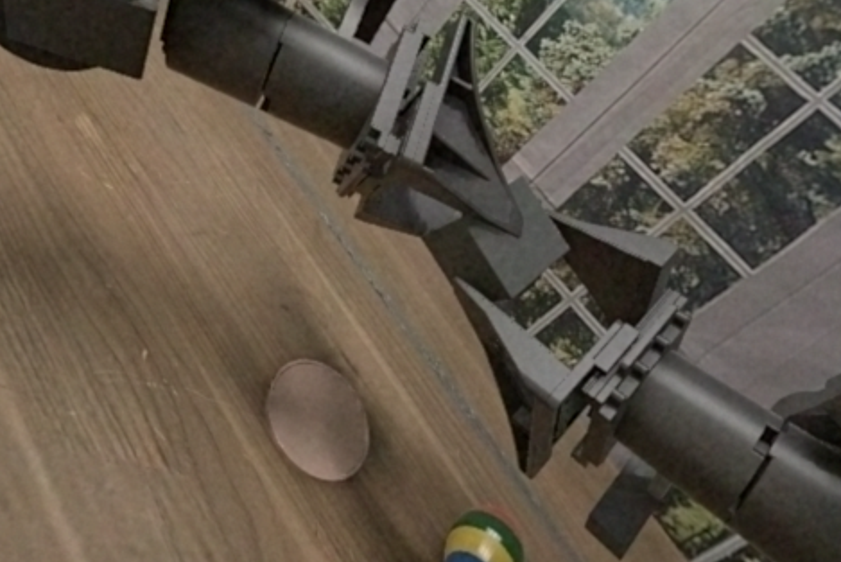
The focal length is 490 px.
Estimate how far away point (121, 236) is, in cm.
35.9
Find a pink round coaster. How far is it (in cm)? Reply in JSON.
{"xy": [307, 419], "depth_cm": 36.6}
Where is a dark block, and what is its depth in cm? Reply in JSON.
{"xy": [461, 252], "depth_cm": 27.9}
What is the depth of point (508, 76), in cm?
74.5
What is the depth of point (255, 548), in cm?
28.4
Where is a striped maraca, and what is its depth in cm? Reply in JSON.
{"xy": [481, 543], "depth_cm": 34.8}
